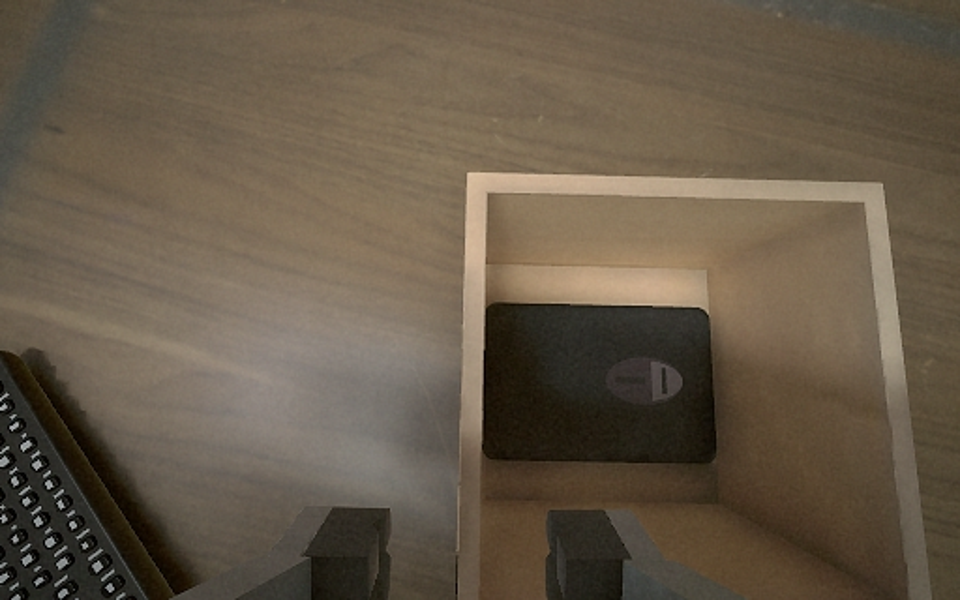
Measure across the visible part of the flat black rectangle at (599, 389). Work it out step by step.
Physical size ≈ 6.7 cm
Opposite edges: (598, 462), (601, 304)
Size in pixels = sqrt((601 - 598)^2 + (462 - 304)^2) = 158 px
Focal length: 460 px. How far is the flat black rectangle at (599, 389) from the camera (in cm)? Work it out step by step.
Distance from the camera = focal length * physical size / size in pixels = 460 * 6.7 / 158 = 19.5 cm
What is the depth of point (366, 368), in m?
0.20
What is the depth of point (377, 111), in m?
0.22
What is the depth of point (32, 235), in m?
0.21
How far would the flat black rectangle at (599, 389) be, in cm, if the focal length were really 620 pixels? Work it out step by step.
Distance from the camera = focal length * physical size / size in pixels = 620 * 6.7 / 158 = 26.3 cm
